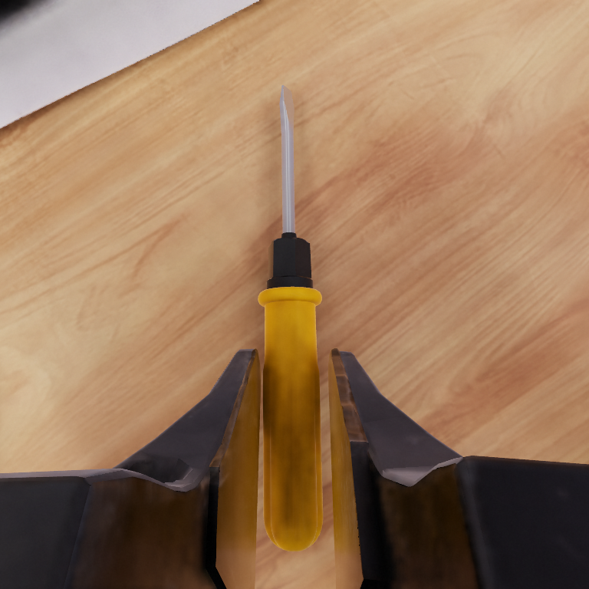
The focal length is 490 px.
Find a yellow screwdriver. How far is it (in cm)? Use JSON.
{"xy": [294, 511], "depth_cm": 13.2}
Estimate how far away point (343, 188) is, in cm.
18.9
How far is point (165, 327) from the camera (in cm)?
18.6
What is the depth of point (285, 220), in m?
0.154
